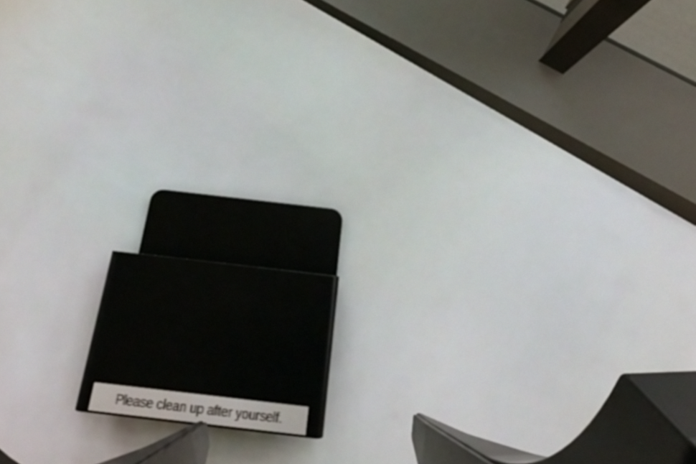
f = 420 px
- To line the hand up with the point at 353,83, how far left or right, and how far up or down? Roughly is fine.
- right 3 cm; up 9 cm
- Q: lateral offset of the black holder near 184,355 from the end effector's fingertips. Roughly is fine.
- left 6 cm
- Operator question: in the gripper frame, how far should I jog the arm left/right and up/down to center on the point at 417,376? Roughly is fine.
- right 6 cm; down 6 cm
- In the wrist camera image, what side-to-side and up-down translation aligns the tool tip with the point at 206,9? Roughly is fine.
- left 7 cm; up 14 cm
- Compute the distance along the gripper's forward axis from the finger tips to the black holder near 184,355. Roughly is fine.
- 6 cm
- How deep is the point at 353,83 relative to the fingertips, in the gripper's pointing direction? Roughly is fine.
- 19 cm
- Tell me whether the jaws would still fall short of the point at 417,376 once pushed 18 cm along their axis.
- no
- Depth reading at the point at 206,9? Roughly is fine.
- 31 cm
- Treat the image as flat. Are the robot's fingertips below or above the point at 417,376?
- below
